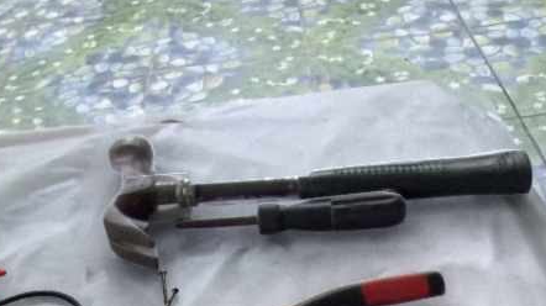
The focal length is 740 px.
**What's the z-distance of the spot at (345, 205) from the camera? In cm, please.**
43.7

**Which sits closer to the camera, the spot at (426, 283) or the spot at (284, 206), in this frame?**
spot at (426, 283)

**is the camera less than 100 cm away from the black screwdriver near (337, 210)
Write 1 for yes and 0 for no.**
1

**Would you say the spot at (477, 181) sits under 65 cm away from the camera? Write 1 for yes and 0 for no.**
1

